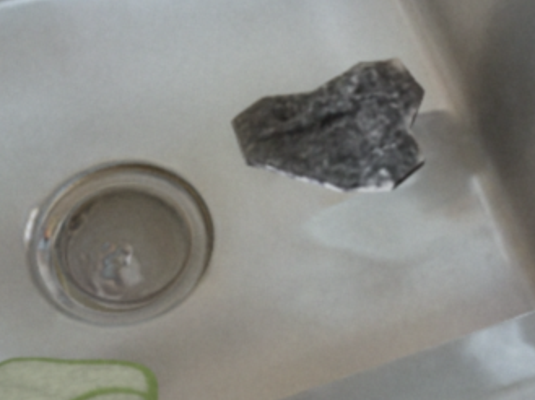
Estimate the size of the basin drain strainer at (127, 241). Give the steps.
Real size ≈ 8.5 cm
Edges: (78, 291), (172, 196)
Size in pixels = √((172 − 78)² + (291 − 196)²) = 134 px
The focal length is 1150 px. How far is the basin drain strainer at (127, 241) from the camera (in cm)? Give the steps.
Depth = focal length × real size ÷ size in pixels = 1150 × 8.5 ÷ 134 = 72.9 cm
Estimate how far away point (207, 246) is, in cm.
74.1
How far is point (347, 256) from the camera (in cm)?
73.0
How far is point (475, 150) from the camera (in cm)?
76.5
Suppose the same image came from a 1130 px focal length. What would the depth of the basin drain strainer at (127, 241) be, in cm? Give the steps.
Depth = focal length × real size ÷ size in pixels = 1130 × 8.5 ÷ 134 = 71.7 cm
